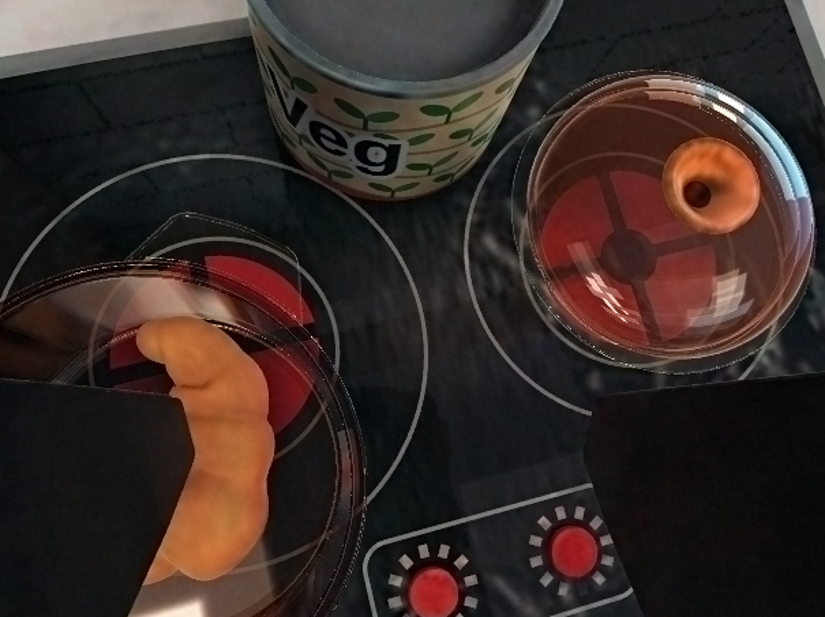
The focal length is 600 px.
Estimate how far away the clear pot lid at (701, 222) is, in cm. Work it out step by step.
Real size ≈ 8.0 cm
Endpoints: (511, 222), (815, 222)
Apparent size = 815 - 511 = 304 px
Depth = focal length * real size / apparent size = 600 * 8.0 / 304 = 15.8 cm
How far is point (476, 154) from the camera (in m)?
0.16
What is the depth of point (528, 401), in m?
0.16
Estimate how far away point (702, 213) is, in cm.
14.9
